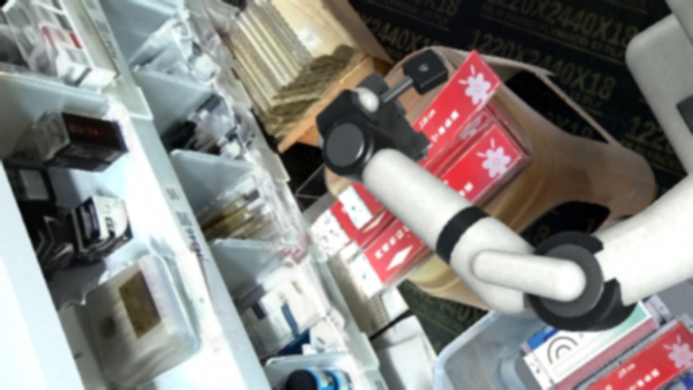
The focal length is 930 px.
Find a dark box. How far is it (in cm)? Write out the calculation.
Location: (54, 145)
Edge pixels: (35, 136), (126, 148)
Size in pixels = sqrt((126 - 35)**2 + (148 - 136)**2) = 92 px
Physical size ~ 12.9 cm
Distance from the camera = focal length * physical size / size in pixels = 930 * 12.9 / 92 = 130.4 cm
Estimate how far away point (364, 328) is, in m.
1.827
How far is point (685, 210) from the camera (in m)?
0.759
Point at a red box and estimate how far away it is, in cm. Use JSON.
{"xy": [471, 98], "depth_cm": 119.7}
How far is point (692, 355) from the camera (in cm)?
141.5
